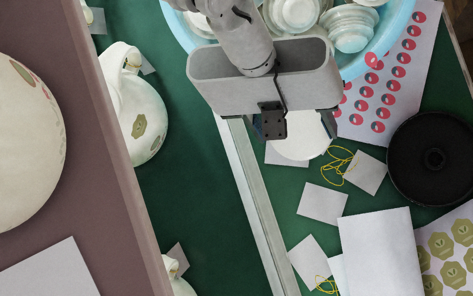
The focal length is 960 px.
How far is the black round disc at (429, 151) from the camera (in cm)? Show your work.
Physical span ≈ 13.9 cm
Endpoints: (429, 110), (429, 207)
Span in the image = 207 - 110 = 97 px
Depth = focal length · physical span / span in the image = 960 · 13.9 / 97 = 137.6 cm
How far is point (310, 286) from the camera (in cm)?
140.4
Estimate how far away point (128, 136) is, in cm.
127.0
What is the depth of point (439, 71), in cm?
140.7
